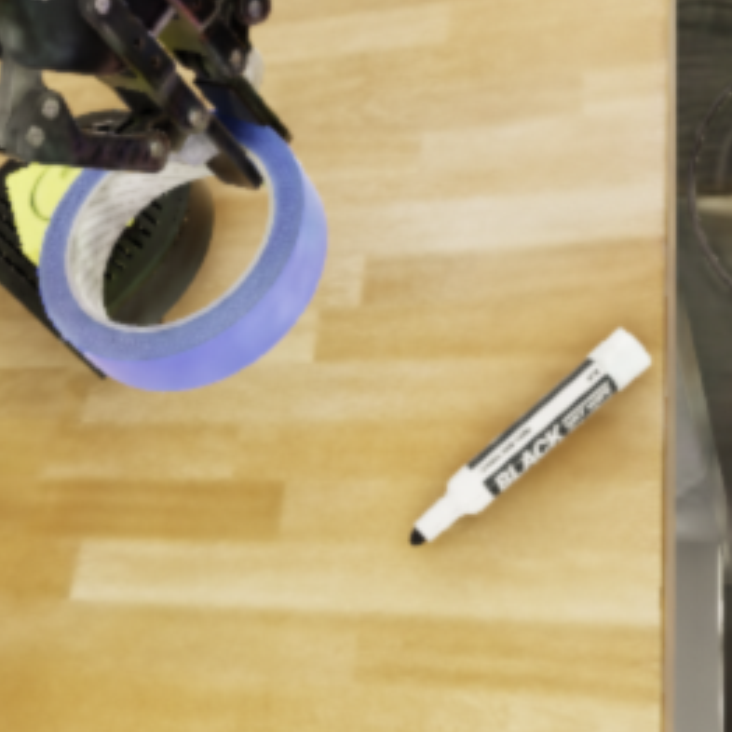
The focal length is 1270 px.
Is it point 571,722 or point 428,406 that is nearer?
point 571,722

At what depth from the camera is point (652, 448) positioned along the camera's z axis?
49.5 cm

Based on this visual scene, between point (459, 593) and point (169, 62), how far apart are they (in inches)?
8.92

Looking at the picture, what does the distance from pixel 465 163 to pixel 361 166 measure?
0.166 feet

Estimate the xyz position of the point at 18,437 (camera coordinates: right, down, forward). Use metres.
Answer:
(-0.161, 0.033, 0.590)

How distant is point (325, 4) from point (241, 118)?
21.8 centimetres

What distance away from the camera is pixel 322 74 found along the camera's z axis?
2.067 feet

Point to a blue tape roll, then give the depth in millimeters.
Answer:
(208, 350), 425 millimeters

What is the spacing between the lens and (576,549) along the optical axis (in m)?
0.487

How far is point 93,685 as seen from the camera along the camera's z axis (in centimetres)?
52.3

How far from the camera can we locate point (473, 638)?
0.484 metres

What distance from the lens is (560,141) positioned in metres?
0.569

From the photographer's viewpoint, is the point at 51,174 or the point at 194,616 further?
the point at 51,174

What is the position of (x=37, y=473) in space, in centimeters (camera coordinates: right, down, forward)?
(-14.9, 4.8, 57.8)

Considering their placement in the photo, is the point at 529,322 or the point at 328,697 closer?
the point at 328,697

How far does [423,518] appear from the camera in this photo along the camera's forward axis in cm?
49.7

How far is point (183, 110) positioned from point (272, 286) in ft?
0.218

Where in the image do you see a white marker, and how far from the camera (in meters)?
[523,434], 0.494 meters

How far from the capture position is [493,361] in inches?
20.92
